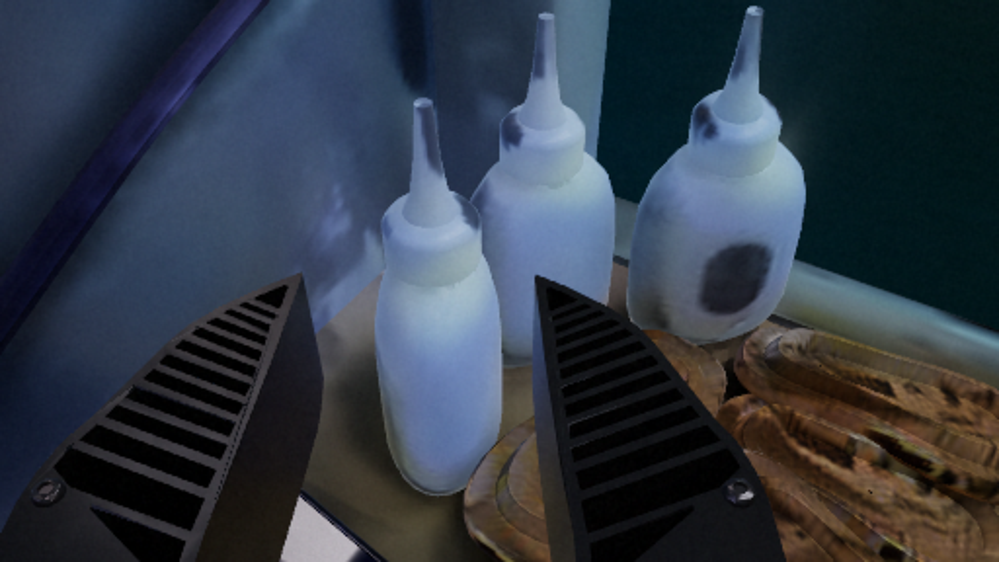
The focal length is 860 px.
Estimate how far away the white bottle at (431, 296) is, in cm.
19.5
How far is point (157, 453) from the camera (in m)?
0.107
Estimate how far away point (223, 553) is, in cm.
10.2
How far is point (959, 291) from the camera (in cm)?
27.6
